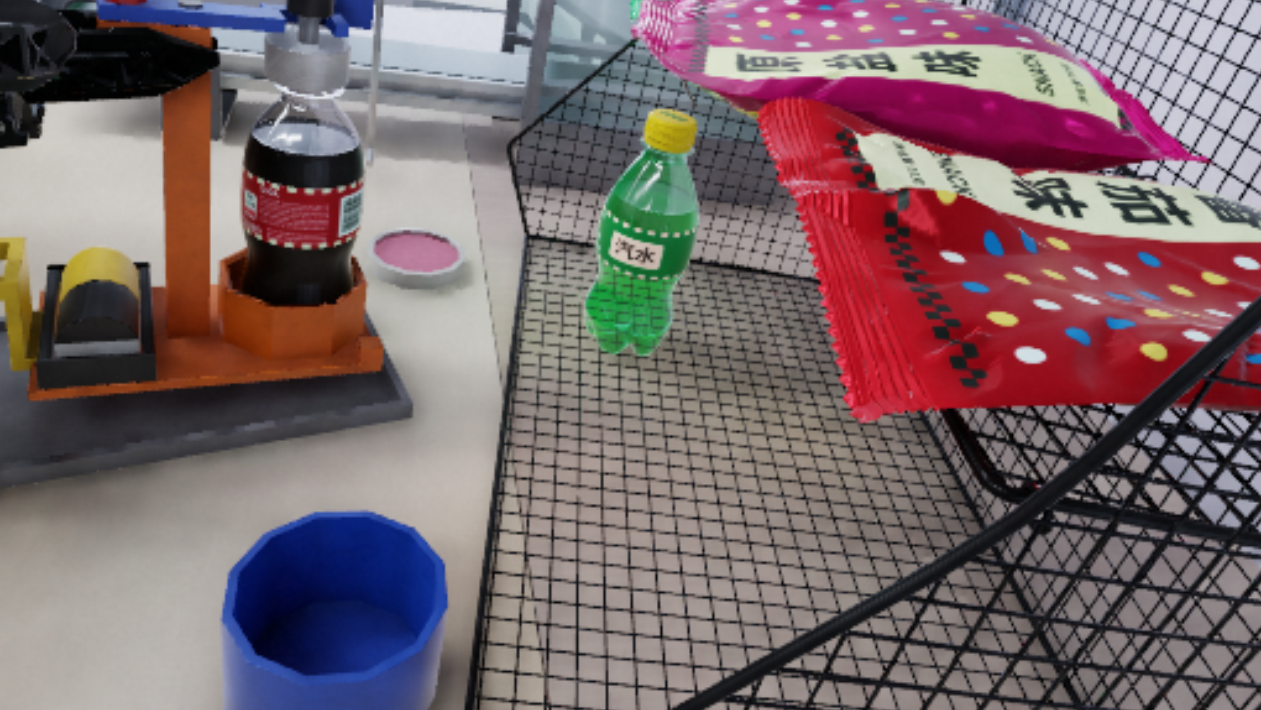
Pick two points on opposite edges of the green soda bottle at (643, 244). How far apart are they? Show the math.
Real size ≈ 13.3 cm
Opposite edges: (616, 353), (667, 151)
Apparent size = sqrt((667 - 616)^2 + (353 - 151)^2) = 208 px
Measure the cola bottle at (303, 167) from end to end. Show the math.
Real size ≈ 10.8 cm
Opposite edges: (294, 303), (309, 92)
Apparent size = sqrt((309 - 294)^2 + (303 - 92)^2) = 212 px
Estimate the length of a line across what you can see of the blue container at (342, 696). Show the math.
Real size ≈ 7.3 cm
Opposite edges: (222, 649), (442, 642)
Apparent size = sqrt((442 - 222)^2 + (649 - 642)^2) = 220 px
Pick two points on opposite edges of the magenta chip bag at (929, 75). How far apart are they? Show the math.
Real size ≈ 19.9 cm
Opposite edges: (638, 21), (1154, 117)
Apparent size = sqrt((1154 - 638)^2 + (117 - 21)^2) = 525 px
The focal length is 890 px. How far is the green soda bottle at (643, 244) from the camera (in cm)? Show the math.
Distance from the camera = focal length * real size / apparent size = 890 * 13.3 / 208 = 56.9 cm
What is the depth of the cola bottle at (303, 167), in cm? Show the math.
Distance from the camera = focal length * real size / apparent size = 890 * 10.8 / 212 = 45.3 cm
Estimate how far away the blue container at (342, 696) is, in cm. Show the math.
Distance from the camera = focal length * real size / apparent size = 890 * 7.3 / 220 = 29.5 cm
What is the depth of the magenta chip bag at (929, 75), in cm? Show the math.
Distance from the camera = focal length * real size / apparent size = 890 * 19.9 / 525 = 33.7 cm
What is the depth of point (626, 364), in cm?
57.1
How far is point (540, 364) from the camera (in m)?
0.549
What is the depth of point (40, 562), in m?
0.366
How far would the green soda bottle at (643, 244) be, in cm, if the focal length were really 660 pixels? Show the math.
Distance from the camera = focal length * real size / apparent size = 660 * 13.3 / 208 = 42.2 cm
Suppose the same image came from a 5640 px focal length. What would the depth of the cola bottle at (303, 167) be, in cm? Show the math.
Distance from the camera = focal length * real size / apparent size = 5640 * 10.8 / 212 = 287.3 cm
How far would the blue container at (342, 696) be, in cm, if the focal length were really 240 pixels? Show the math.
Distance from the camera = focal length * real size / apparent size = 240 * 7.3 / 220 = 8.0 cm
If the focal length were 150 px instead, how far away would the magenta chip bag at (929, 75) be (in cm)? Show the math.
Distance from the camera = focal length * real size / apparent size = 150 * 19.9 / 525 = 5.7 cm
